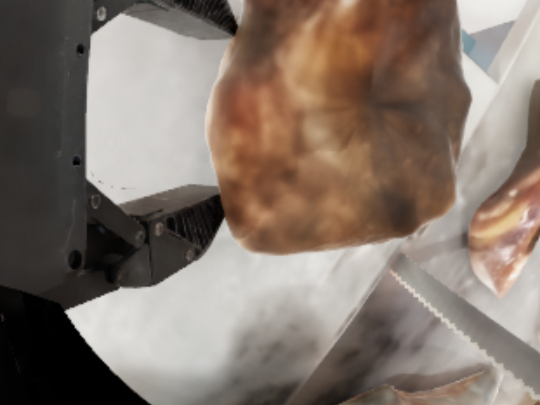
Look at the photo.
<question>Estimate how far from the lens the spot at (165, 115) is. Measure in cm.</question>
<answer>Roughly 21.2 centimetres from the viewpoint.</answer>
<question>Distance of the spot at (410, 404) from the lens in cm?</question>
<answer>The camera is 24.6 centimetres from the spot at (410, 404).</answer>
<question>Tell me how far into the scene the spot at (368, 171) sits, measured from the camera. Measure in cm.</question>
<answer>Somewhere near 16.1 centimetres.</answer>
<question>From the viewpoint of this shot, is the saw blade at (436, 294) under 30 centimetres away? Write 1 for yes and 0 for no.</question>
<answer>1</answer>
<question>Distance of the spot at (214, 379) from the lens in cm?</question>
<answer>That's 25.0 centimetres.</answer>
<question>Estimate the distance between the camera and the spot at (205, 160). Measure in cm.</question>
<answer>21.9 centimetres or so.</answer>
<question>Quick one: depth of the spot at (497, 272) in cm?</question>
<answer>It's about 24.0 centimetres away.</answer>
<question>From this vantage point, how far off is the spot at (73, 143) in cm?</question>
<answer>Roughly 8.1 centimetres.</answer>
